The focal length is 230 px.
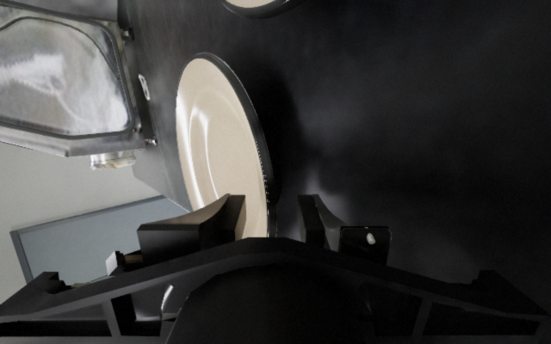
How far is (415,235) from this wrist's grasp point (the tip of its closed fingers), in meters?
0.09

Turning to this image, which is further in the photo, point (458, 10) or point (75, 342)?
point (458, 10)

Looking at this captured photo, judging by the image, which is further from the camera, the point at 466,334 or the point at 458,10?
the point at 458,10

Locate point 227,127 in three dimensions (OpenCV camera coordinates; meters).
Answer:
(-0.050, -0.047, 0.237)

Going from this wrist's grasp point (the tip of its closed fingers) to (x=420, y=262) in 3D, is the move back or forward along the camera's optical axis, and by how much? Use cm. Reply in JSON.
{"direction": "back", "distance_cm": 2.5}

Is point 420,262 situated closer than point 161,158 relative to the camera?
Yes

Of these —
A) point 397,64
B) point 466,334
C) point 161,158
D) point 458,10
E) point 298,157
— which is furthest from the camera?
point 161,158

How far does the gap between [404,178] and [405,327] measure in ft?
0.26

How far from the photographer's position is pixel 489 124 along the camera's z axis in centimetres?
9.6

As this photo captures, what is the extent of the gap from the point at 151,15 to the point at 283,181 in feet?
1.77

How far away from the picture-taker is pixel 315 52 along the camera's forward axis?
0.531 feet

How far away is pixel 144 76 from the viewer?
727mm

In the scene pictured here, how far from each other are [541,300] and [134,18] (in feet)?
3.02

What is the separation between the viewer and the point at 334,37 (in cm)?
14.7

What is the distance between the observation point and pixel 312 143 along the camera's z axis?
183 millimetres

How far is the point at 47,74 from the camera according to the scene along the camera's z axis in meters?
0.62

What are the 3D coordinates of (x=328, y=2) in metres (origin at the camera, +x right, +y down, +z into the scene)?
(0.034, -0.110, 0.146)

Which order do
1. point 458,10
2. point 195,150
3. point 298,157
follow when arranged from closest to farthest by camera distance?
1. point 458,10
2. point 298,157
3. point 195,150

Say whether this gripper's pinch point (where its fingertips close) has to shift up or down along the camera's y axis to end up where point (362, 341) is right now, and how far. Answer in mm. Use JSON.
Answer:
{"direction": "down", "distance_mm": 17}

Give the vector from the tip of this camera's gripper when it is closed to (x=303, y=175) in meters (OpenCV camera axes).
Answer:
(0.027, -0.021, 0.043)

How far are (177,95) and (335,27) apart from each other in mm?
201

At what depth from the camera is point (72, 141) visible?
2.143 feet

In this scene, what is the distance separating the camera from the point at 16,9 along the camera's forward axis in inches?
22.74

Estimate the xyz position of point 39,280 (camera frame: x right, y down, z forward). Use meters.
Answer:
(-0.085, 0.039, 0.081)

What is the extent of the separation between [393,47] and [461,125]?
0.05m

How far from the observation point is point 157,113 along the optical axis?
682mm

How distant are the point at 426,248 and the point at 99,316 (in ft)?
0.50
